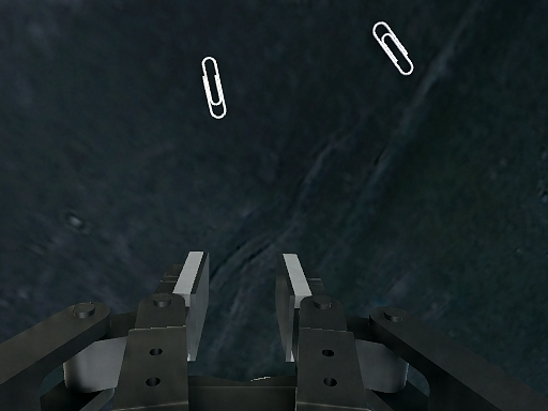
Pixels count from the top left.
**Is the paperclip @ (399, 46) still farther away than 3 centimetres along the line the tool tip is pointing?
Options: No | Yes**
Yes

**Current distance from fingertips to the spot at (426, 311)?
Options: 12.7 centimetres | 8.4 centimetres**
12.7 centimetres

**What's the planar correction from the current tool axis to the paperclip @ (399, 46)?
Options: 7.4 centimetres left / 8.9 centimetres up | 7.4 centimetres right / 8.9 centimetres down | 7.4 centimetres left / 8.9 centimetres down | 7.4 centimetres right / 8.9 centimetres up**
7.4 centimetres right / 8.9 centimetres up

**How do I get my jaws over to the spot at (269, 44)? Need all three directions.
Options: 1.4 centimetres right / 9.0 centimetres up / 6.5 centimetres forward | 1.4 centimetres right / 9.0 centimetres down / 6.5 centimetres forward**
1.4 centimetres right / 9.0 centimetres up / 6.5 centimetres forward

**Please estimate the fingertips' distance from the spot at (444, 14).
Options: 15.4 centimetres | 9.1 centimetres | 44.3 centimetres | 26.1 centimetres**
15.4 centimetres

